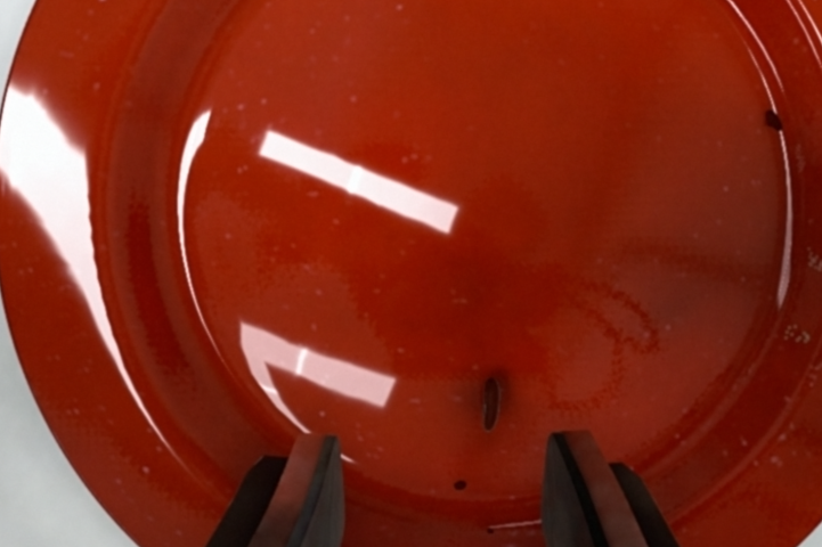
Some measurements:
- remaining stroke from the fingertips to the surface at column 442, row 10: 0.048 m
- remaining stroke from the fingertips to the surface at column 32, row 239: 0.027 m
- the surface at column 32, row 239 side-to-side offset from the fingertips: Left 0.102 m
